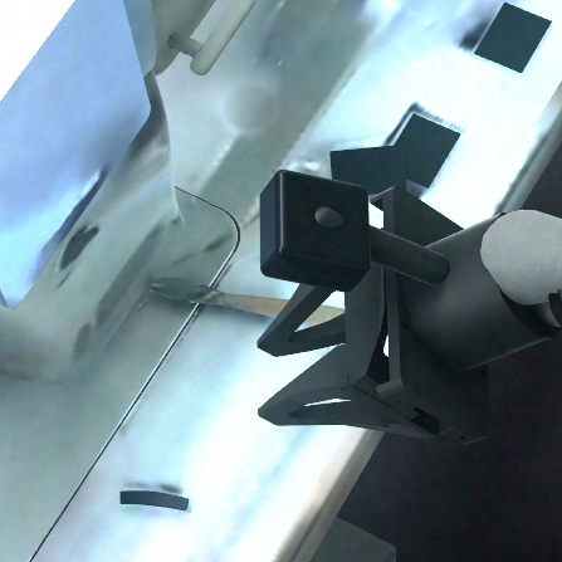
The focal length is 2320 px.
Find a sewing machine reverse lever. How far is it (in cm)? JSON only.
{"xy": [213, 44], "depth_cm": 109.0}
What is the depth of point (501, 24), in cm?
124.0
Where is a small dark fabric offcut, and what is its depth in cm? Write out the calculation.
Location: (166, 501)
Endpoints: (119, 495), (188, 503)
Size in pixels = √((188 − 119)² + (503 − 495)²) = 69 px
Real size ≈ 3.4 cm
Depth = focal length × real size / size in pixels = 2320 × 3.4 / 69 = 114.3 cm
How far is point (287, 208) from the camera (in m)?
0.94
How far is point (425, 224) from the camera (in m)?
1.02
